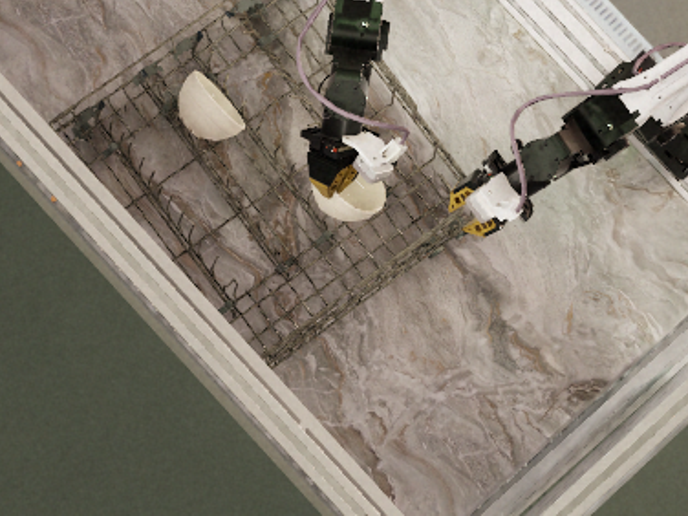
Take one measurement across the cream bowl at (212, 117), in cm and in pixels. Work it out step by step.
Physical size ≈ 10.3 cm
Edge pixels: (182, 88), (231, 136)
Size in the image = sqrt((231 - 182)^2 + (136 - 88)^2) = 69 px
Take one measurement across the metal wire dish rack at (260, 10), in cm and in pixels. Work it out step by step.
Physical size ≈ 50.2 cm
Edge pixels: (175, 33), (363, 303)
Size in the image = sqrt((363 - 175)^2 + (303 - 33)^2) = 329 px
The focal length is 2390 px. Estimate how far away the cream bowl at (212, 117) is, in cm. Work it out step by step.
Distance from the camera = focal length * physical size / size in the image = 2390 * 10.3 / 69 = 356.8 cm
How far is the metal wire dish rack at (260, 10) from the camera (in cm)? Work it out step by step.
Distance from the camera = focal length * physical size / size in the image = 2390 * 50.2 / 329 = 364.7 cm
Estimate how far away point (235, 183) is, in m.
3.702
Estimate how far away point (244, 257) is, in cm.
368.8
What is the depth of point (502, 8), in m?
3.747
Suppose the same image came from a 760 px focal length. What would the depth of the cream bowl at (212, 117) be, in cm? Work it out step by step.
Distance from the camera = focal length * physical size / size in the image = 760 * 10.3 / 69 = 113.4 cm
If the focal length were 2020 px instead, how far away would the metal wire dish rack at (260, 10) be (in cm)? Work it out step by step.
Distance from the camera = focal length * physical size / size in the image = 2020 * 50.2 / 329 = 308.2 cm
